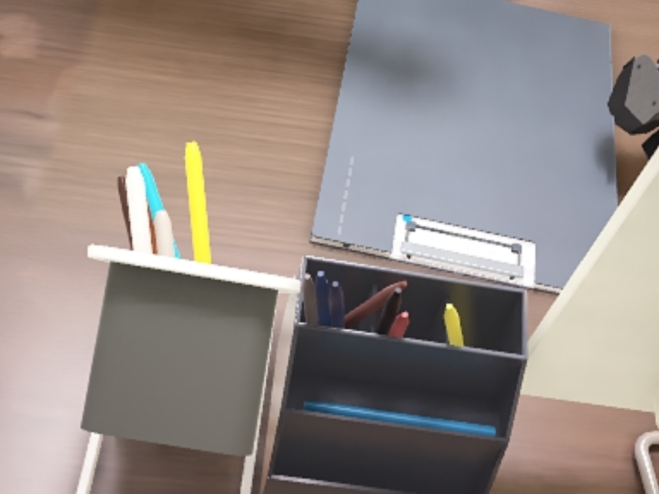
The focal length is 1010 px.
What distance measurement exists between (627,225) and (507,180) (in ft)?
1.174

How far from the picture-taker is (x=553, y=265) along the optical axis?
768 mm

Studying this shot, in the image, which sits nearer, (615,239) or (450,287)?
(615,239)

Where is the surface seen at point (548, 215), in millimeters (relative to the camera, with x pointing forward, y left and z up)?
(798, -174, 25)

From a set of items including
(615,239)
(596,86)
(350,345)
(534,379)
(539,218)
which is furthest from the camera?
(596,86)

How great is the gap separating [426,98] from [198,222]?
37.3 cm

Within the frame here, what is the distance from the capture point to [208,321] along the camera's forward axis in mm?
483

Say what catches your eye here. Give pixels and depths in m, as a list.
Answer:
- pen holder (177, 347): 0.480 m
- yellow pen (198, 206): 0.534 m
- clipboard folder (513, 165): 0.824 m
- yellow writing utensil (448, 318): 0.497 m

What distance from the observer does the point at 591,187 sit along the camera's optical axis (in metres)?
0.823

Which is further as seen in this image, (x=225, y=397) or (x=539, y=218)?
(x=539, y=218)

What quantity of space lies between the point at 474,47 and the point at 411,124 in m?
0.122

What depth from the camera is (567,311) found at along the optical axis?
1.721 feet

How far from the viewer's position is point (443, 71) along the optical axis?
0.878 metres

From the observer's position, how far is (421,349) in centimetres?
54.5

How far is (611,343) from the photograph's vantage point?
0.549 m

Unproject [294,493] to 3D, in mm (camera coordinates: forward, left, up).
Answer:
(592, 21, -145)

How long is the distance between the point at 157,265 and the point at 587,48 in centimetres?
59.1

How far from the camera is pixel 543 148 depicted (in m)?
0.841
